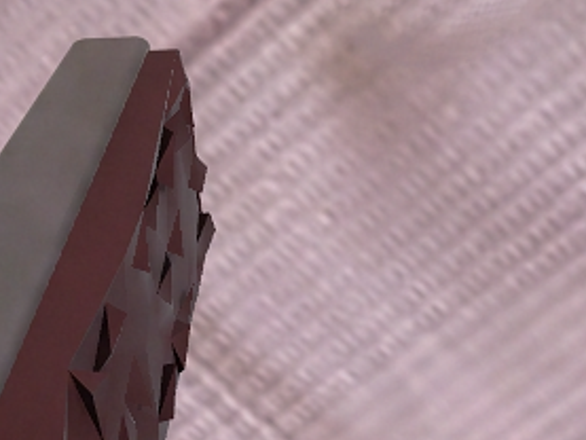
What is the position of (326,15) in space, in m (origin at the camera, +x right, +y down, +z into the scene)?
(0.004, -0.024, 0.123)

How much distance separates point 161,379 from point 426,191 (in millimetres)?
74

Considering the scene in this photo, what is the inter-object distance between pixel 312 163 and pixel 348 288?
1.8 cm

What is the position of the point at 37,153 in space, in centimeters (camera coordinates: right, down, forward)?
(-1.4, -0.4, 5.9)

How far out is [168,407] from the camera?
2.41 inches

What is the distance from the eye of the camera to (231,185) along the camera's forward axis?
13.2cm

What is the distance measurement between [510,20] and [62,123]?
0.073m

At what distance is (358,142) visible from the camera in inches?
5.08

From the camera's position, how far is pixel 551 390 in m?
0.142

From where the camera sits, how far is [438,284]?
13.6 centimetres

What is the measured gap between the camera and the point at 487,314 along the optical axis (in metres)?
0.138

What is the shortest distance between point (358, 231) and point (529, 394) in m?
0.034

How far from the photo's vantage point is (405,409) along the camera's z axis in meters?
0.145

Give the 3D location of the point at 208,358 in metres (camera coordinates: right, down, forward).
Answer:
(-0.011, 0.019, 0.143)

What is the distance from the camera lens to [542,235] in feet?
0.435

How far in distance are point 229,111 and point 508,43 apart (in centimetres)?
3.4

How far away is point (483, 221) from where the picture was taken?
13.2 cm
